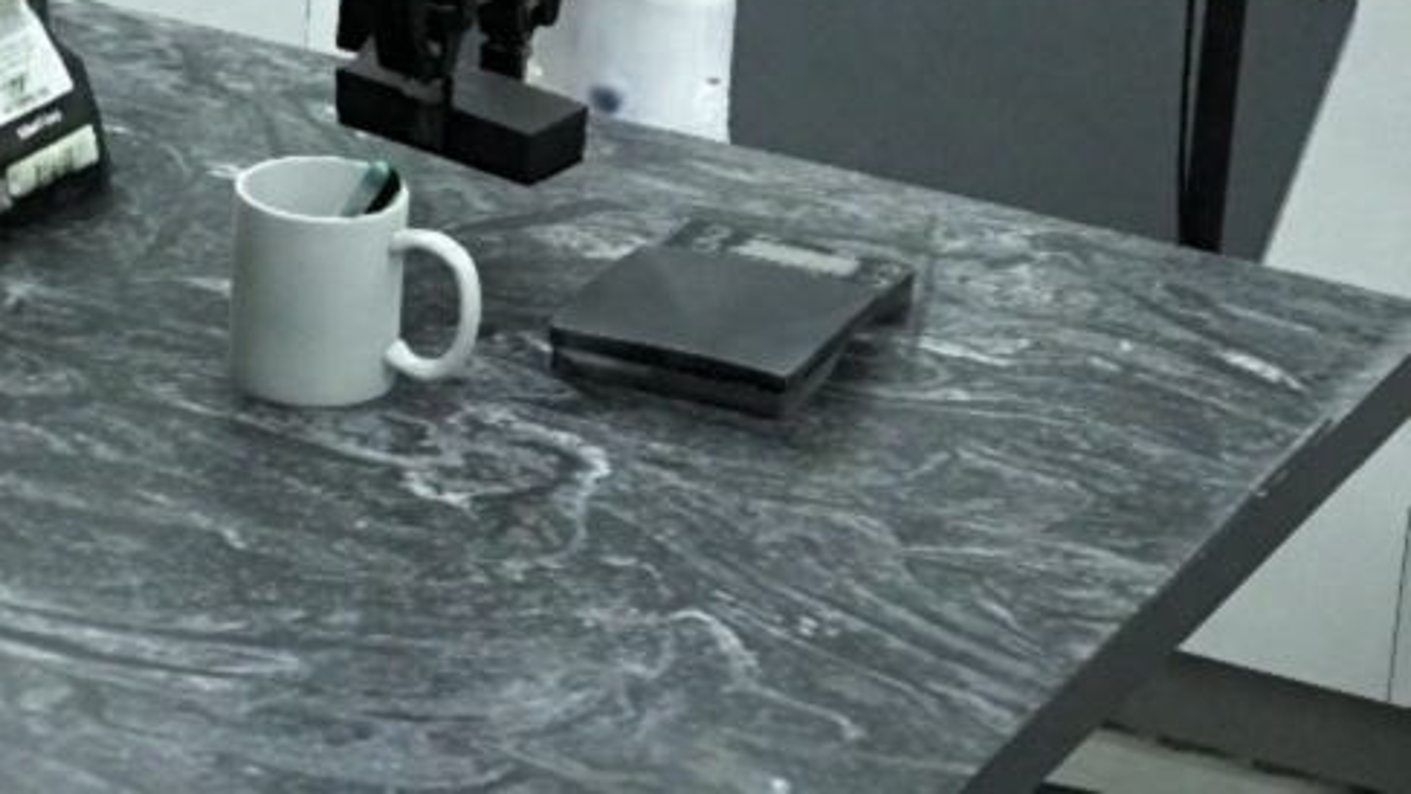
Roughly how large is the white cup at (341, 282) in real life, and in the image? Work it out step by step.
Actual span ≈ 11.6 cm
Edge pixels: (232, 278), (477, 289)
Span in pixels = sqrt((477 - 232)^2 + (289 - 278)^2) = 245 px
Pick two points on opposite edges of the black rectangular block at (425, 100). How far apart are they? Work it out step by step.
Actual span ≈ 13.3 cm
Edge pixels: (336, 71), (581, 153)
Span in pixels = sqrt((581 - 336)^2 + (153 - 71)^2) = 258 px
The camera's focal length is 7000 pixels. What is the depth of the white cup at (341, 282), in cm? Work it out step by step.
Distance = focal length * actual span / span in pixels = 7000 * 11.6 / 245 = 331.4 cm
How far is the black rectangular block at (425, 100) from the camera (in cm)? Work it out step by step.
Distance = focal length * actual span / span in pixels = 7000 * 13.3 / 258 = 360.9 cm
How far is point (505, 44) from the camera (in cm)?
349.2
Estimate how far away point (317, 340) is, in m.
3.257
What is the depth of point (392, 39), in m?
3.421
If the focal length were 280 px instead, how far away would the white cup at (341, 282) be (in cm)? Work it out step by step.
Distance = focal length * actual span / span in pixels = 280 * 11.6 / 245 = 13.3 cm
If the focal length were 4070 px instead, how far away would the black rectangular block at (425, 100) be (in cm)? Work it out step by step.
Distance = focal length * actual span / span in pixels = 4070 * 13.3 / 258 = 209.8 cm
